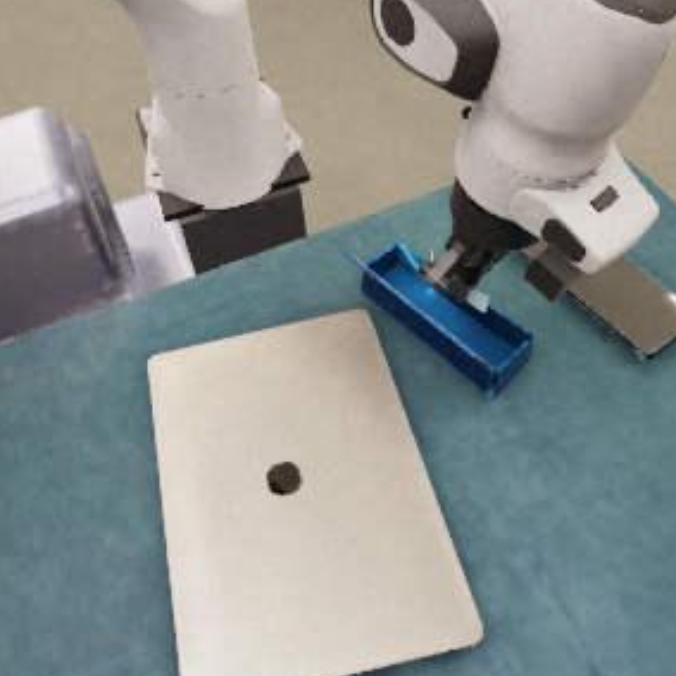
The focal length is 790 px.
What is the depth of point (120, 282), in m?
1.003
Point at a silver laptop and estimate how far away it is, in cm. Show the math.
Pixel: (270, 551)
Edges: (167, 535), (428, 474)
Apparent size = √((428 - 167)² + (535 - 474)²) = 268 px
Real size ≈ 21.0 cm
Depth = focal length × real size / apparent size = 790 × 21.0 / 268 = 61.9 cm
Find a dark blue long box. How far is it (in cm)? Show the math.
Pixel: (491, 358)
Edges: (378, 257), (518, 372)
Apparent size = √((518 - 378)² + (372 - 257)²) = 181 px
Real size ≈ 17.0 cm
Depth = focal length × real size / apparent size = 790 × 17.0 / 181 = 74.2 cm
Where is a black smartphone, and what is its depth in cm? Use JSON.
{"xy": [670, 317], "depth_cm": 69.4}
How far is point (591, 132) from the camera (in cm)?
43.2
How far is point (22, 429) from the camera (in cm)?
70.9
